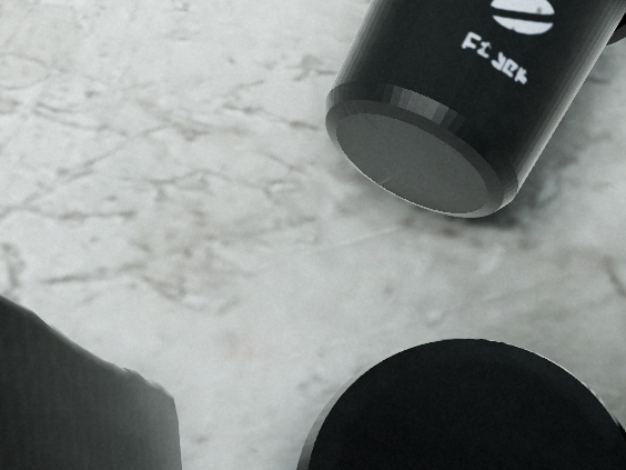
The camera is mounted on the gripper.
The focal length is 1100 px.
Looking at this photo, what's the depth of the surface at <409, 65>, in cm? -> That's 12.2 cm.
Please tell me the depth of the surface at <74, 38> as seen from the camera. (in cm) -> About 16.2 cm from the camera.
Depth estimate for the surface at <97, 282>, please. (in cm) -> Depth: 13.9 cm.
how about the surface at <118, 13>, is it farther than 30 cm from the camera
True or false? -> False
